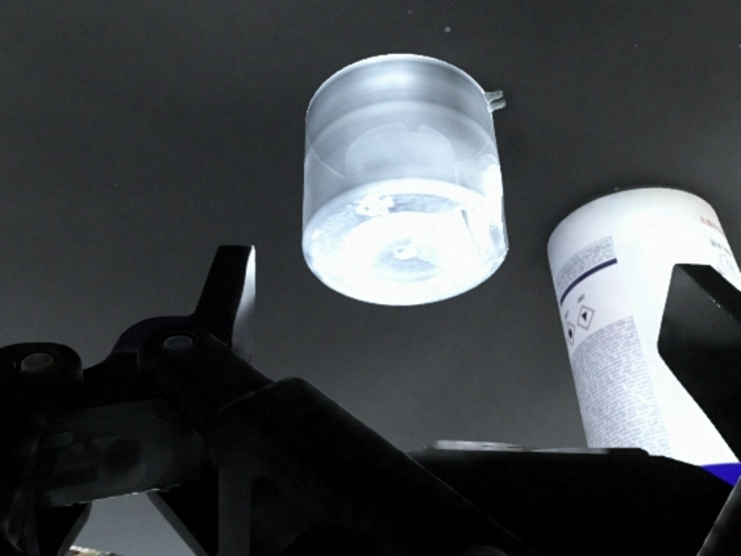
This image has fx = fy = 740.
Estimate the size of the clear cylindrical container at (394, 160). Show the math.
Actual span ≈ 7.5 cm
Edge pixels: (405, 54), (405, 305)
Span in the image = 305 - 54 = 251 px
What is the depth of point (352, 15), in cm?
20.9
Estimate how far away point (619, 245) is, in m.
0.246
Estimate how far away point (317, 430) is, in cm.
8.5
